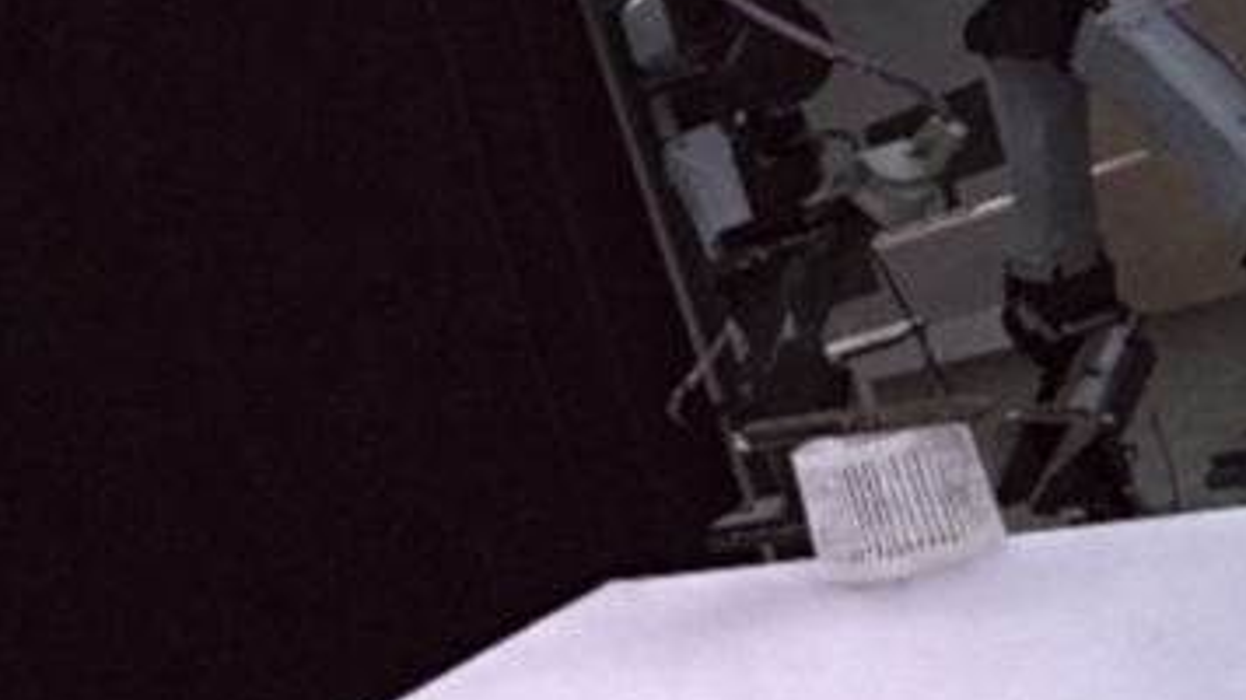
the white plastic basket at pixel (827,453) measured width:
9.5 centimeters.
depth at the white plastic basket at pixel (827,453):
86.5 centimeters.
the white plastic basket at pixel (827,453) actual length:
13.6 centimeters.
